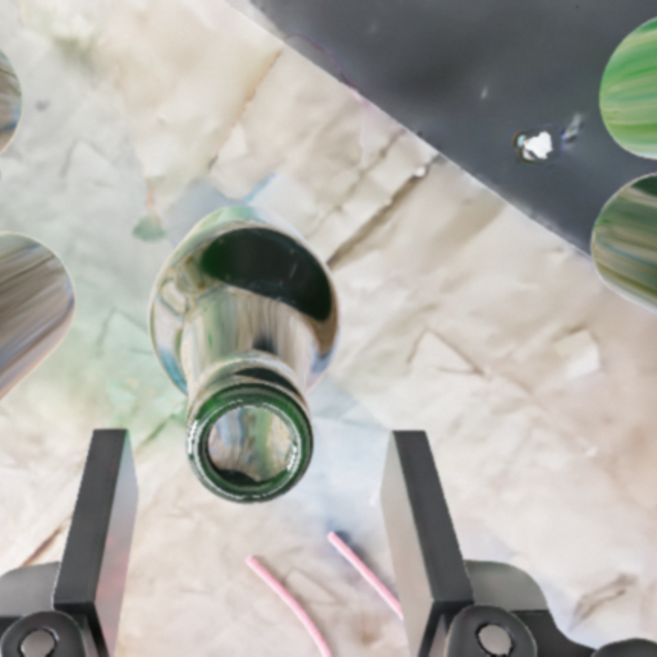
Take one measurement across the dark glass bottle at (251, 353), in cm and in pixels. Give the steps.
Real span ~ 6.3 cm
Opposite edges: (168, 379), (342, 325)
Apparent span = sqrt((342 - 168)**2 + (379 - 325)**2) = 182 px
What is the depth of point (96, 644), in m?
0.115
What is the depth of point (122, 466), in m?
0.131
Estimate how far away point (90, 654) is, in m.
0.111
